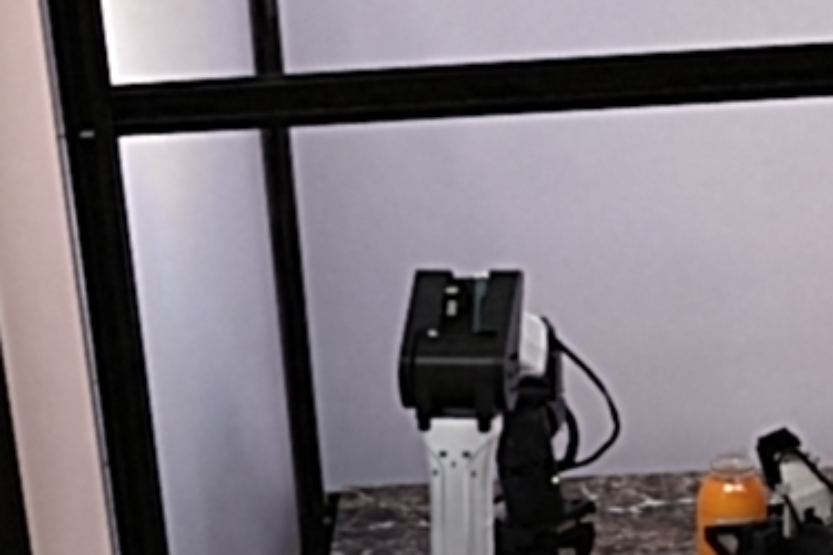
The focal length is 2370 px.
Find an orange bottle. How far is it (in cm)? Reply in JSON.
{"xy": [734, 473], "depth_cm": 216.7}
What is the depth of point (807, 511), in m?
2.135
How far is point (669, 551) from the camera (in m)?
2.536
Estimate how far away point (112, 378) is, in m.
1.635
